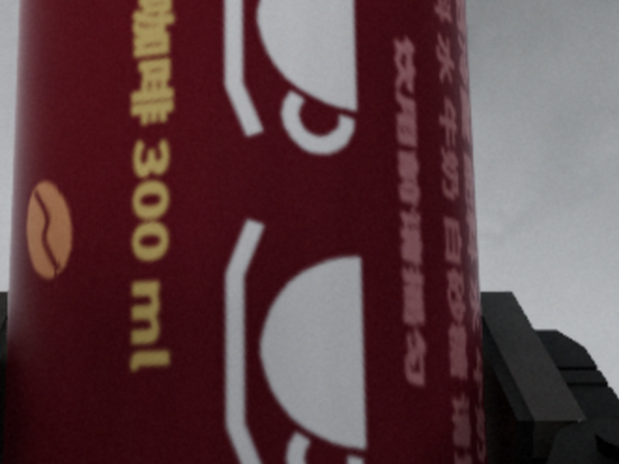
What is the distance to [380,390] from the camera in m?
0.120

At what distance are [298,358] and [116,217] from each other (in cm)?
2.3

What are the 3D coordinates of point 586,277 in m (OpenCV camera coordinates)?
(0.067, 0.011, 0.311)

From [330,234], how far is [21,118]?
0.040 meters

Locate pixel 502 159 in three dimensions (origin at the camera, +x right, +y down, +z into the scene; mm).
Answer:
(44, -17, 294)

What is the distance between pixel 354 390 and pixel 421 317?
0.011 metres

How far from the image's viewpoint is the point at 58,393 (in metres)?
0.122

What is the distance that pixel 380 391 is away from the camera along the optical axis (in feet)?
0.394

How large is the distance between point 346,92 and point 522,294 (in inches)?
7.70

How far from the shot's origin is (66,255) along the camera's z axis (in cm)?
12.5

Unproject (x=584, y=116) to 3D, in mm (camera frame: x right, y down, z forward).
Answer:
(62, -26, 290)

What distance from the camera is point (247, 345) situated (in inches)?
4.61

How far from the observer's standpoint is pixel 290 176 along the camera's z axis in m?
0.121

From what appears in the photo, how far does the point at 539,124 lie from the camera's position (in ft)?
0.953

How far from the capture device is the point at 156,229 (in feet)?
0.394

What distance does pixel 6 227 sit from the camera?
0.293 meters
